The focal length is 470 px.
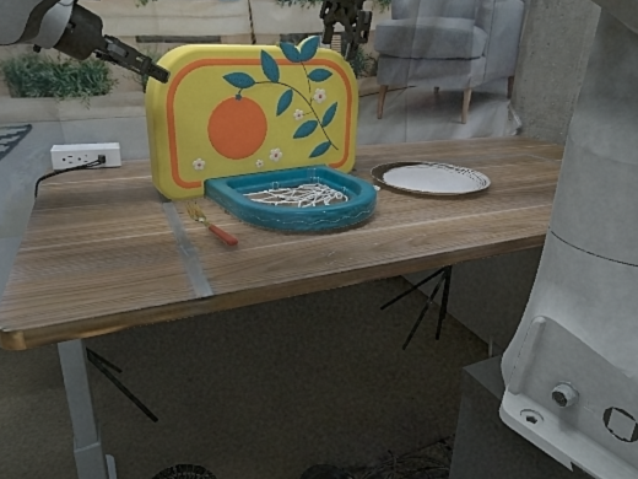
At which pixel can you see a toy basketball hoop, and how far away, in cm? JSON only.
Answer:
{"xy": [249, 97], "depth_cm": 88.7}

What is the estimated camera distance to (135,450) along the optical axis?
146.1cm

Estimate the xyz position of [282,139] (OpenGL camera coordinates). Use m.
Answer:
(-0.073, 0.205, -0.957)

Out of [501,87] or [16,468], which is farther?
[501,87]

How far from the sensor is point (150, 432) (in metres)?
1.52

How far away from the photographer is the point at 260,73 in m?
0.88

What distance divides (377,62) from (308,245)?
815 mm

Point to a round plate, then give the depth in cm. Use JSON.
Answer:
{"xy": [437, 176], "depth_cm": 110.3}

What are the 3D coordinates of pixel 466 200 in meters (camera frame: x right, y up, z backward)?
(0.297, 0.079, -0.945)

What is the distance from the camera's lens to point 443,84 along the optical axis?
1.49 meters

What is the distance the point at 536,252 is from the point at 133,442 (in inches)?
57.97

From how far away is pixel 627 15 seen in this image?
0.25 meters

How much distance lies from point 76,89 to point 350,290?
1608 millimetres

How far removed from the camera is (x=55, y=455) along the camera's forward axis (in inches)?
56.63

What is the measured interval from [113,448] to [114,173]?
886 millimetres

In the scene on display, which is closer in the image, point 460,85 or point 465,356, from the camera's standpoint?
point 460,85

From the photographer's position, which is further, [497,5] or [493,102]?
[493,102]

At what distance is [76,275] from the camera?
1.999ft

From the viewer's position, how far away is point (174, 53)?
2.642ft
